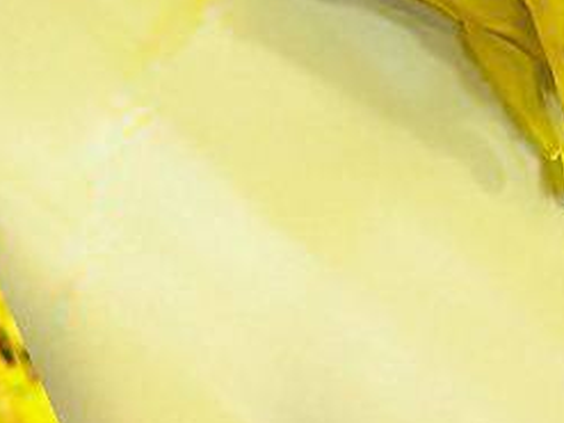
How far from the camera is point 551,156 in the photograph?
0.818 ft

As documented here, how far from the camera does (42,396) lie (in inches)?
8.35

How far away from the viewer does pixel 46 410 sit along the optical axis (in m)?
0.21

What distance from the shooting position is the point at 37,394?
8.33 inches
